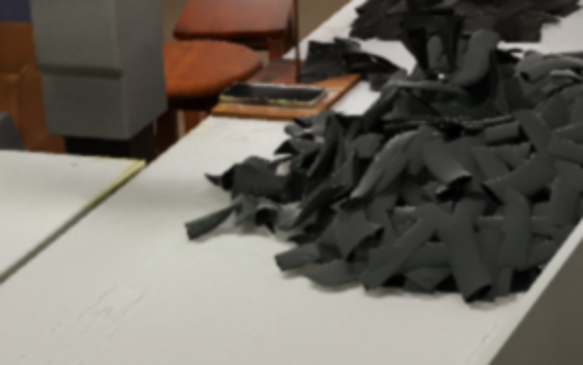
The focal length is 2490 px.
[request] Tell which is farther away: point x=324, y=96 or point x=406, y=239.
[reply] Point x=324, y=96
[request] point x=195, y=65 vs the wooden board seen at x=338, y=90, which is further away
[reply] Point x=195, y=65
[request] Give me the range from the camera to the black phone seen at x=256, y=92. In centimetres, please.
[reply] 401 cm
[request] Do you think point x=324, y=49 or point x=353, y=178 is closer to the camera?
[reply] Point x=353, y=178
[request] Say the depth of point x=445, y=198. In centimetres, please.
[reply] 338 cm
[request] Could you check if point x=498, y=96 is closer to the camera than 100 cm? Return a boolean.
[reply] False
